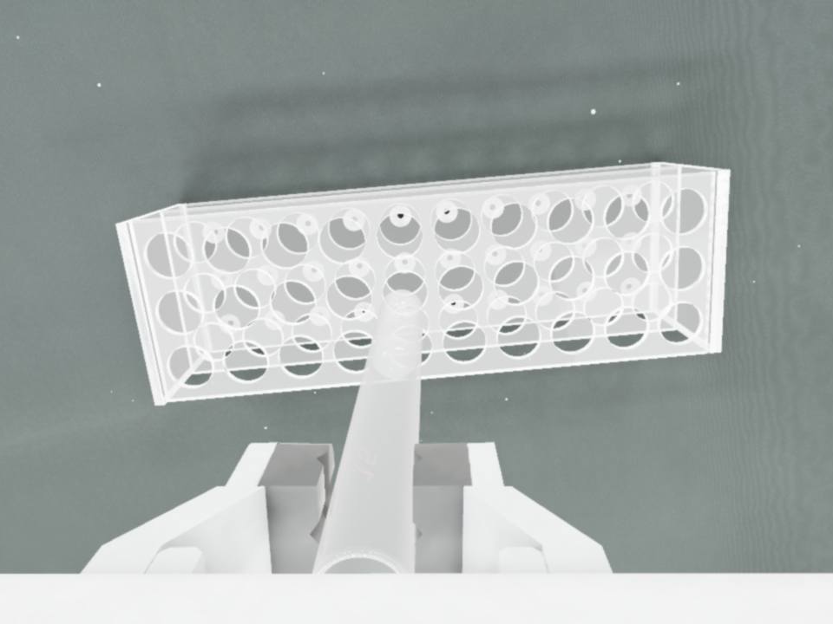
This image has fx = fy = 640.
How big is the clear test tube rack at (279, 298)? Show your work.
Real size ≈ 25.3 cm
Edge pixels: (133, 308), (726, 252)
Apparent size = √((726 - 133)² + (308 - 252)²) = 596 px
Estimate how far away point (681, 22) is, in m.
0.32
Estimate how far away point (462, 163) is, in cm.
33.2
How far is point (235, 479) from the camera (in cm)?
10.3
